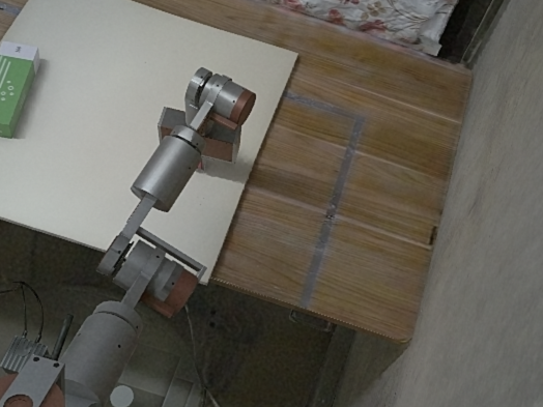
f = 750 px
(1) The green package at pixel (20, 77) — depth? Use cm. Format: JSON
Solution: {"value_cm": 158}
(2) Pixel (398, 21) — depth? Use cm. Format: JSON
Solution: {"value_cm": 181}
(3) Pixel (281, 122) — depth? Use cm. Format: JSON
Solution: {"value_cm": 168}
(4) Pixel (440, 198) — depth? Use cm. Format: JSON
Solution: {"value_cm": 163}
